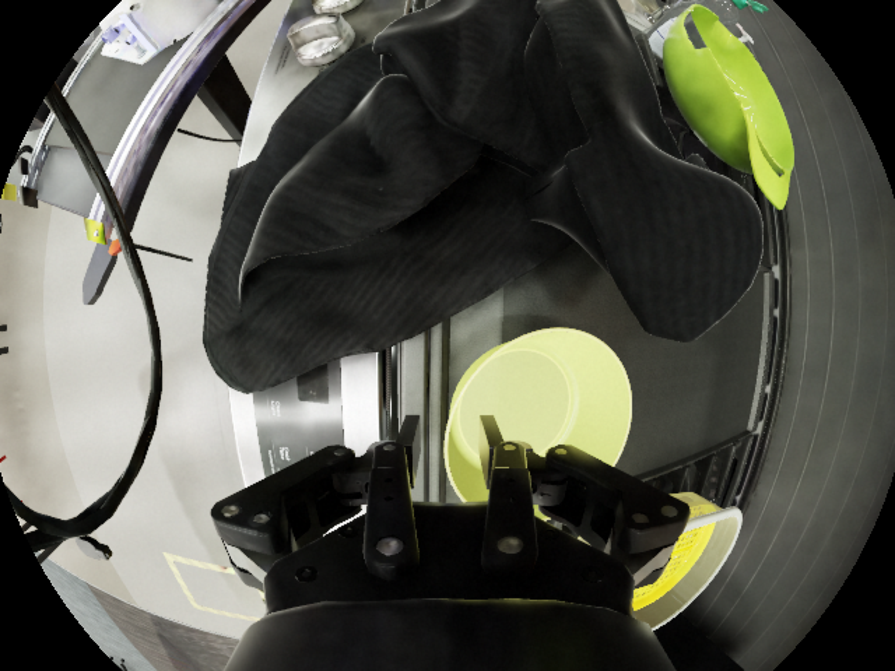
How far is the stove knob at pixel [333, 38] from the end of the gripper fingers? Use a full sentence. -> The gap between the jaw tips and the stove knob at pixel [333, 38] is about 0.297 meters.
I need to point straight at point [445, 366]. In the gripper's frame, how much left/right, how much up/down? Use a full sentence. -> The in-plane displacement from the gripper axis to point [445, 366] amounts to 0.002 meters to the left and 0.027 meters up.
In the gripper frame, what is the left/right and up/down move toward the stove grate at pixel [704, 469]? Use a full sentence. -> The sideways and vertical offset from the gripper's axis to the stove grate at pixel [704, 469] is 0.309 meters to the right and 0.125 meters down.
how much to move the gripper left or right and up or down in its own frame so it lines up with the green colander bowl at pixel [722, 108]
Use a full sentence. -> To center the green colander bowl at pixel [722, 108] on the tool axis, the gripper moves 0.217 meters to the right and 0.230 meters up.
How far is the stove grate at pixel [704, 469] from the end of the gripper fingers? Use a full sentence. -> The gap between the jaw tips and the stove grate at pixel [704, 469] is about 0.349 meters.
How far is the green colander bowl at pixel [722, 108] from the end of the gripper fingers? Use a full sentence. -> The gap between the jaw tips and the green colander bowl at pixel [722, 108] is about 0.316 meters.
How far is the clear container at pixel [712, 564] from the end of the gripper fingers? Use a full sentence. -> The gap between the jaw tips and the clear container at pixel [712, 564] is about 0.406 meters.
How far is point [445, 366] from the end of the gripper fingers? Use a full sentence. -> The gap between the jaw tips and point [445, 366] is about 0.046 meters.
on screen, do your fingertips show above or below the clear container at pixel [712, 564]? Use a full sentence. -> In the picture, the fingertips are above the clear container at pixel [712, 564].
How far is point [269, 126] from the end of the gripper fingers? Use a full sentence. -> The gap between the jaw tips and point [269, 126] is about 0.263 meters.
